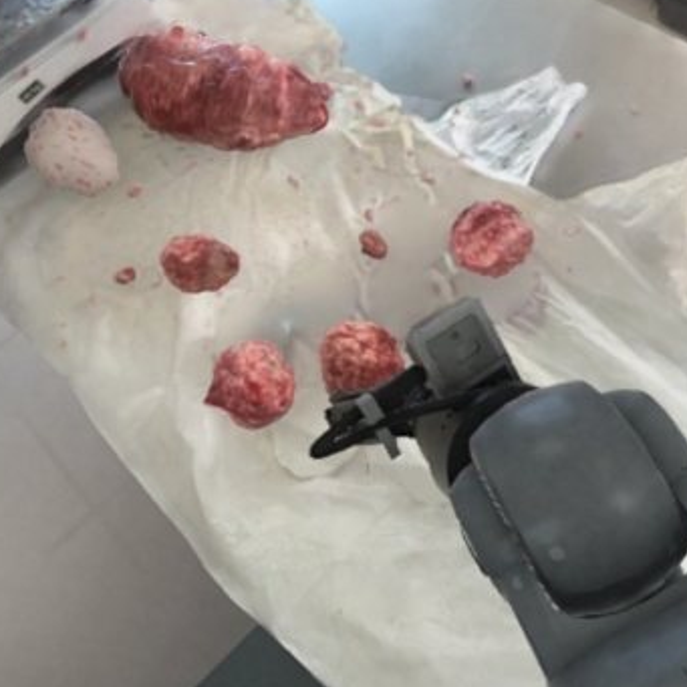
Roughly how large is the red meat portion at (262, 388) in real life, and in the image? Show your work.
Physical size ≈ 7.6 cm
Edge pixels: (216, 360), (290, 406)
Size in the image = sqrt((290 - 216)^2 + (406 - 360)^2) = 87 px
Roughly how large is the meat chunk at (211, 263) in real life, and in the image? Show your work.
Physical size ≈ 8.0 cm
Edge pixels: (161, 263), (239, 263)
Size in the image = 239 - 161 = 78 px
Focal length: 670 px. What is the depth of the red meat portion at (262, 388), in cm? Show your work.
Distance from the camera = focal length * physical size / size in the image = 670 * 7.6 / 87 = 58.5 cm
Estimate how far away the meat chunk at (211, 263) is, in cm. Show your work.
Distance from the camera = focal length * physical size / size in the image = 670 * 8.0 / 78 = 68.7 cm
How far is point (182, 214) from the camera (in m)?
0.731
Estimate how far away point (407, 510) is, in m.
0.557
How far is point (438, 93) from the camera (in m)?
0.771
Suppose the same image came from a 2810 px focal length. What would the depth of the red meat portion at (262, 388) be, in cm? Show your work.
Distance from the camera = focal length * physical size / size in the image = 2810 * 7.6 / 87 = 245.5 cm
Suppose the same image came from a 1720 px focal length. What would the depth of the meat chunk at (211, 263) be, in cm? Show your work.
Distance from the camera = focal length * physical size / size in the image = 1720 * 8.0 / 78 = 176.4 cm
